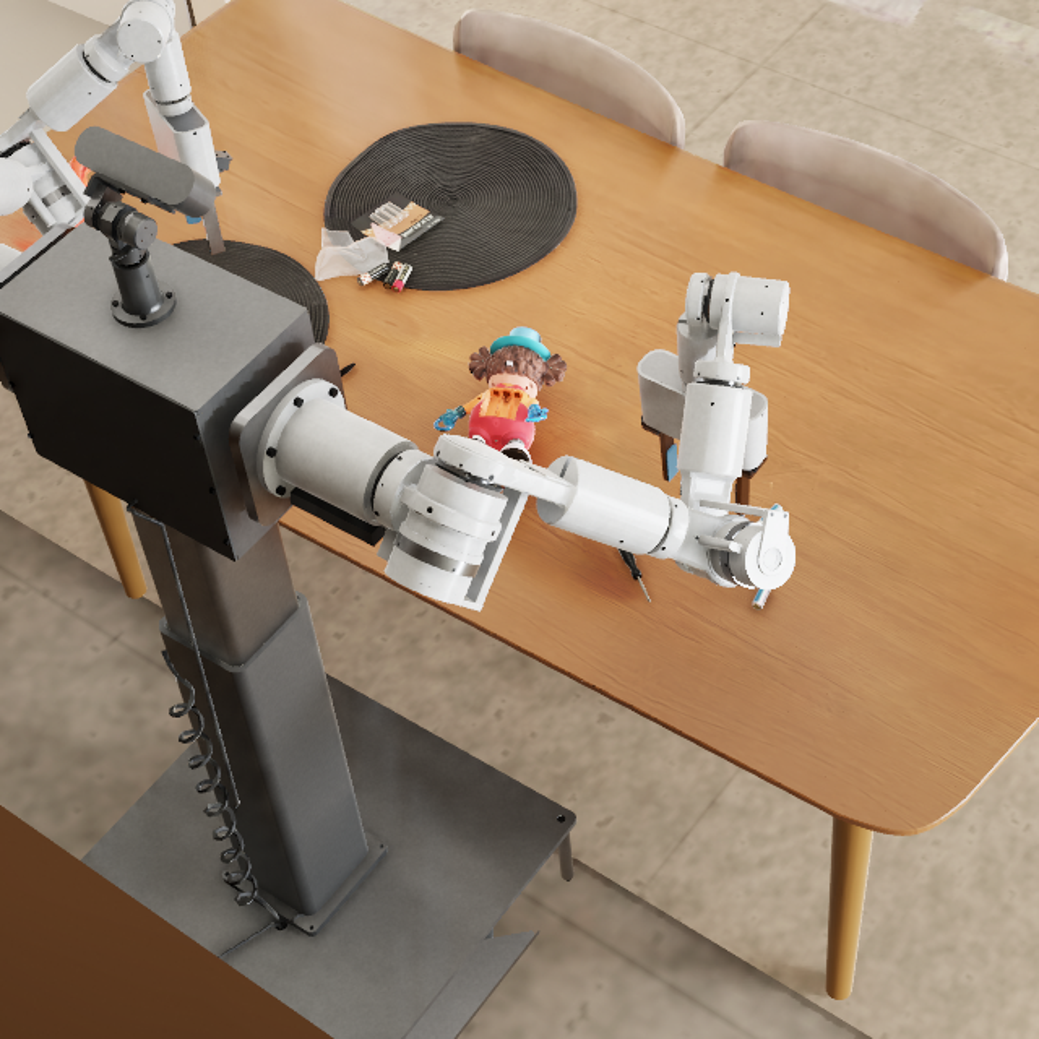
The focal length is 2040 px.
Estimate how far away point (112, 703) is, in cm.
354.0
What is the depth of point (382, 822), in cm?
299.1
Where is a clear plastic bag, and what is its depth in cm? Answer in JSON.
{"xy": [335, 250], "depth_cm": 305.4}
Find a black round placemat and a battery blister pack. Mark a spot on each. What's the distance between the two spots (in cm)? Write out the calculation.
Black round placemat: pixel (505, 182), depth ≈ 314.2 cm
Battery blister pack: pixel (392, 228), depth ≈ 308.9 cm
Offset across the image ≈ 18.8 cm
Depth offset = 314.2 - 308.9 = 5.3 cm
Straight-line distance = sqrt(offset across the image^2 + depth offset^2) = sqrt(18.8^2 + 5.3^2) = 19.5 cm
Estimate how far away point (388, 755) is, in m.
3.068
